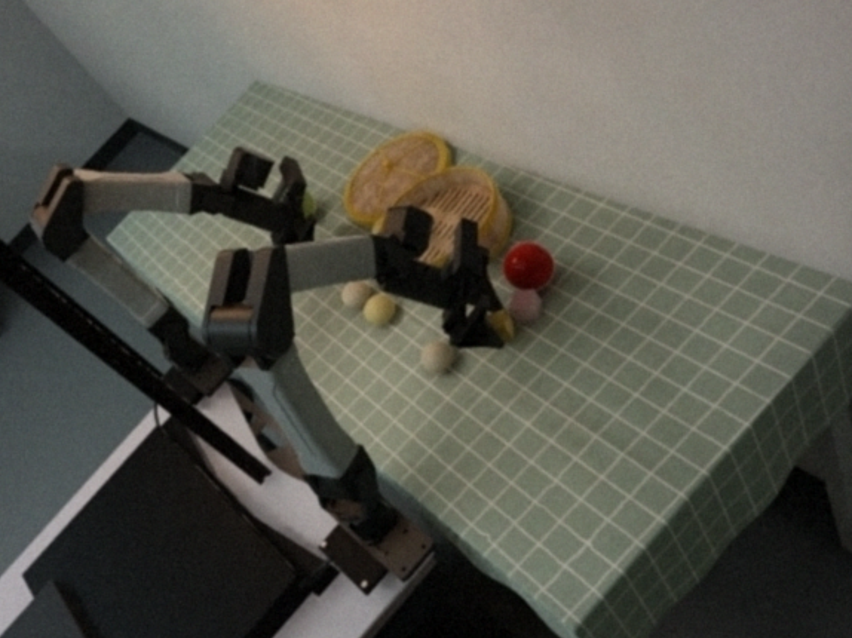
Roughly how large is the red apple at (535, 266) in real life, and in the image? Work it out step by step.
Physical span ≈ 7.5 cm
Endpoints: (503, 266), (554, 266)
Span in pixels = 554 - 503 = 51 px
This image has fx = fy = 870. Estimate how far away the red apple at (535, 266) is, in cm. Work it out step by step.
Distance = focal length * physical span / span in pixels = 870 * 7.5 / 51 = 127.9 cm
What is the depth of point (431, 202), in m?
1.531
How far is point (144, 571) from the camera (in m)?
1.412
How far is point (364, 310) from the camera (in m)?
1.461
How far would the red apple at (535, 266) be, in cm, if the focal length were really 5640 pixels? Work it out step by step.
Distance = focal length * physical span / span in pixels = 5640 * 7.5 / 51 = 829.4 cm
